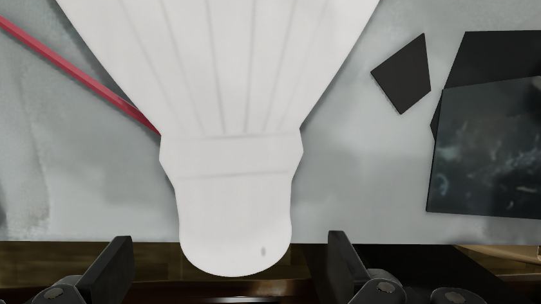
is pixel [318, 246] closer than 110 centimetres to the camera Yep
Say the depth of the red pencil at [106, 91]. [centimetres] 19.8 centimetres
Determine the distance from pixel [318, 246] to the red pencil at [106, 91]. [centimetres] 43.6 centimetres
